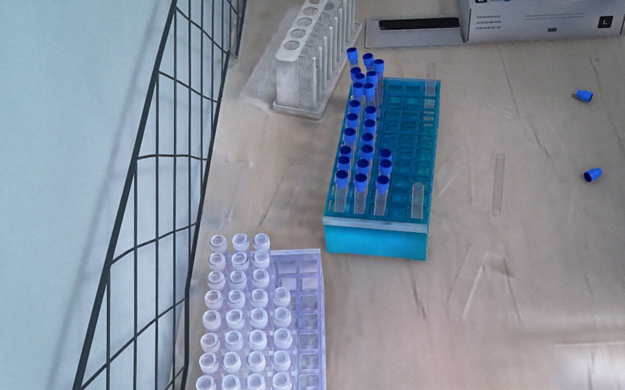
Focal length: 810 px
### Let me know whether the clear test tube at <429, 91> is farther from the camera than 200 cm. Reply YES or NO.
NO

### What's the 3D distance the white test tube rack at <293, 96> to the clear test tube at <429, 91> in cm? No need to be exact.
18 cm

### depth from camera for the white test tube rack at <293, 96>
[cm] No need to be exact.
107 cm

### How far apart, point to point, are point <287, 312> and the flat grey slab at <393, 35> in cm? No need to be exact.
59 cm

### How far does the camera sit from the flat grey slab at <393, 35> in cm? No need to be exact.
119 cm

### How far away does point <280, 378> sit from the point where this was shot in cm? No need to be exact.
70 cm

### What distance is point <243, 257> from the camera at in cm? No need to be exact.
79 cm

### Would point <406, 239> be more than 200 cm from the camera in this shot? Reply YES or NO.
NO

